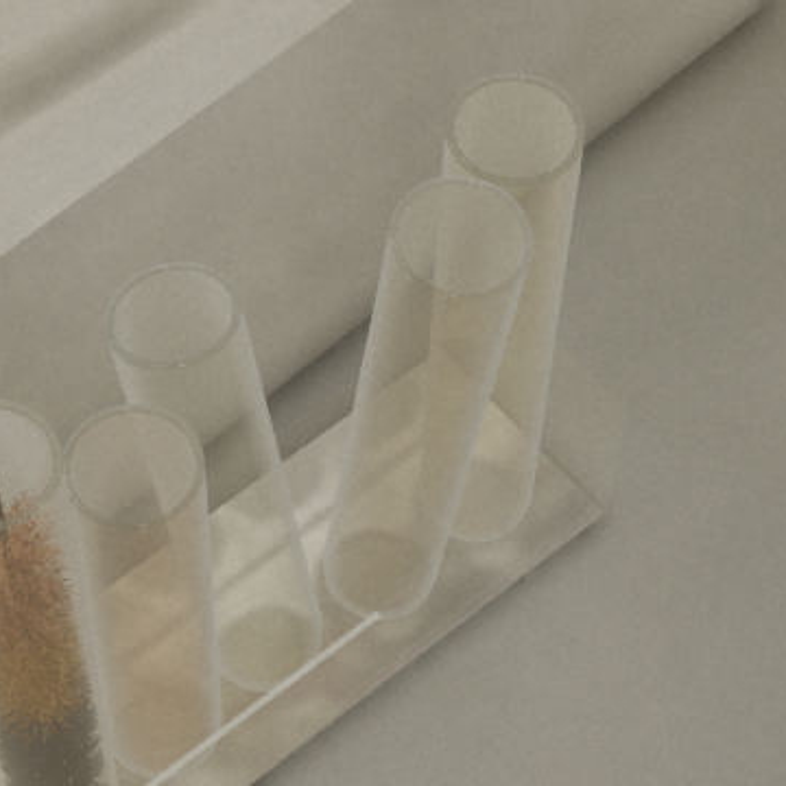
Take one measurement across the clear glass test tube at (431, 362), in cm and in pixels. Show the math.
Real size: about 3.0 cm
Endpoints: (365, 349), (495, 375)
Apparent size = sqrt((495 - 365)^2 + (375 - 349)^2) = 133 px
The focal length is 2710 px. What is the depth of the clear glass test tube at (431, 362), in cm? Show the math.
Distance = focal length * real size / apparent size = 2710 * 3.0 / 133 = 61.1 cm
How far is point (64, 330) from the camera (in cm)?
65.0
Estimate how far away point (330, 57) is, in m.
0.657
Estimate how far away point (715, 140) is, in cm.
81.7
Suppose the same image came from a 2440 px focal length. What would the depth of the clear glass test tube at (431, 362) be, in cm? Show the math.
Distance = focal length * real size / apparent size = 2440 * 3.0 / 133 = 55.0 cm
